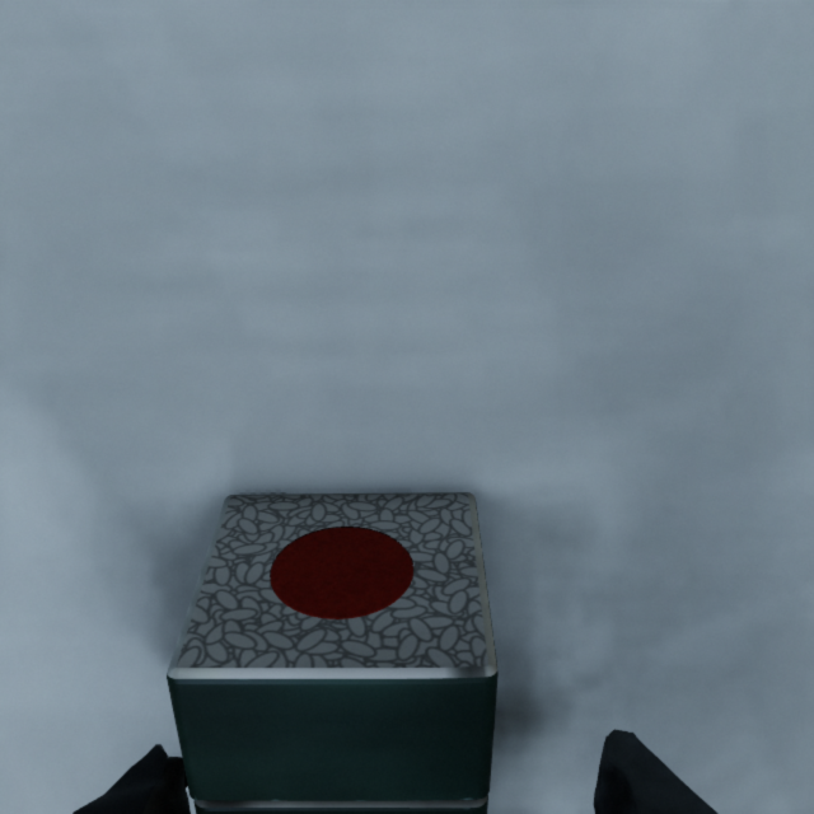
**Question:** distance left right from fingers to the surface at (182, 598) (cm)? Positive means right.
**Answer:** -3.4

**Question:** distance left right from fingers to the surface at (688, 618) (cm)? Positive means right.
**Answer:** 4.8

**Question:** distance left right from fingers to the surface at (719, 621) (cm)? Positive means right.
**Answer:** 5.3

